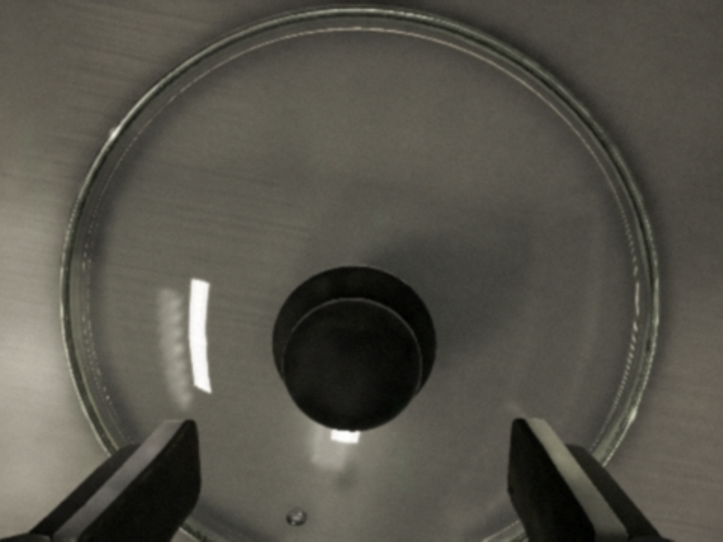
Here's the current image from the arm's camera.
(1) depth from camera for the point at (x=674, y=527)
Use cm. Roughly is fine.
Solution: roughly 20 cm
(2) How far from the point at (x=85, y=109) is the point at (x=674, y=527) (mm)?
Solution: roughly 316 mm
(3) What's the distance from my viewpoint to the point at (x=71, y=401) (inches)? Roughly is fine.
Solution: roughly 8 in
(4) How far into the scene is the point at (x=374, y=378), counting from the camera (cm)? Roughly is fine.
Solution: roughly 14 cm
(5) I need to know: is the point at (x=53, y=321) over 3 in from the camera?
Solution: yes
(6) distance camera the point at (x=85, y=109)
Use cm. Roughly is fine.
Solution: roughly 18 cm
